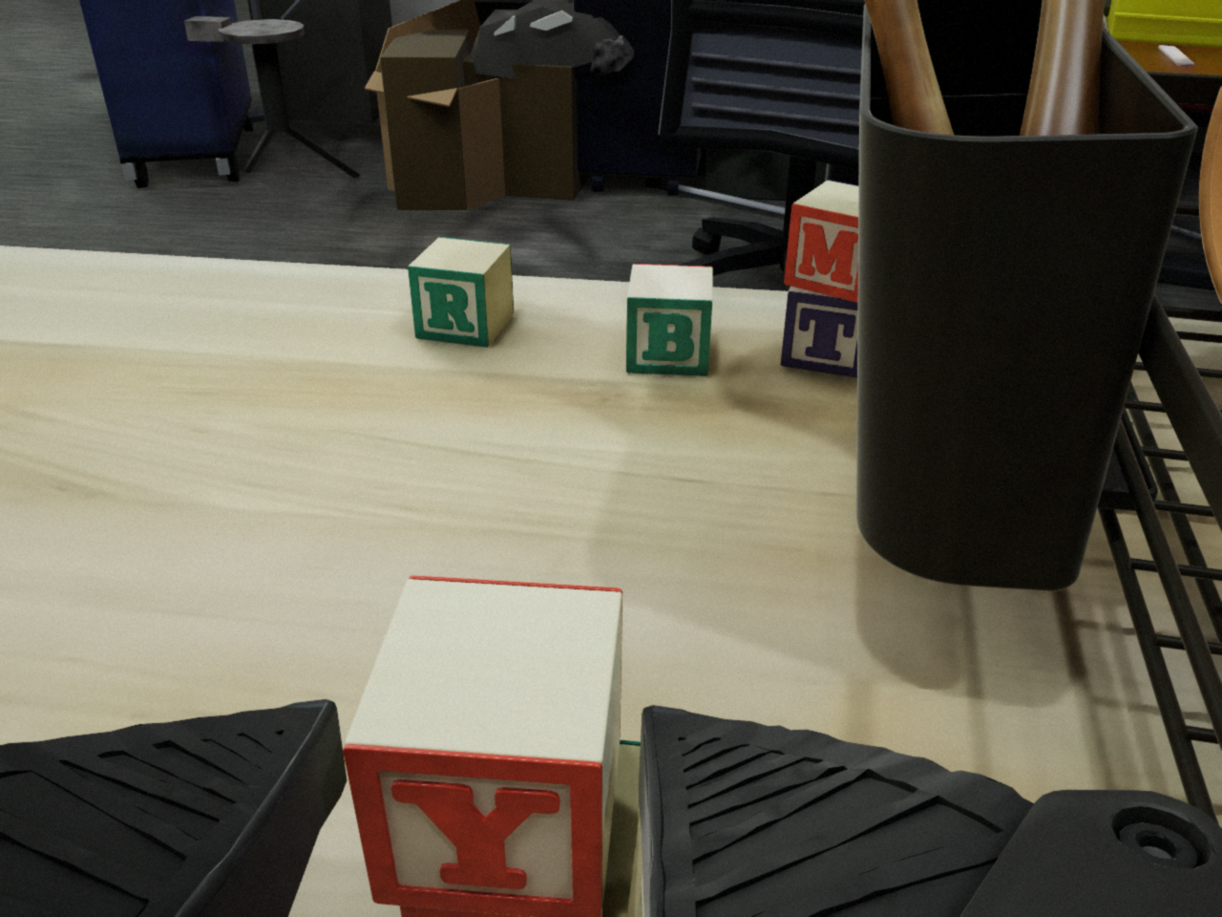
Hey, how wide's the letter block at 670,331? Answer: 2.9 centimeters
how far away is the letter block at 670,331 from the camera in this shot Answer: 36.2 centimeters
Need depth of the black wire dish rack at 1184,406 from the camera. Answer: 16.7 centimeters
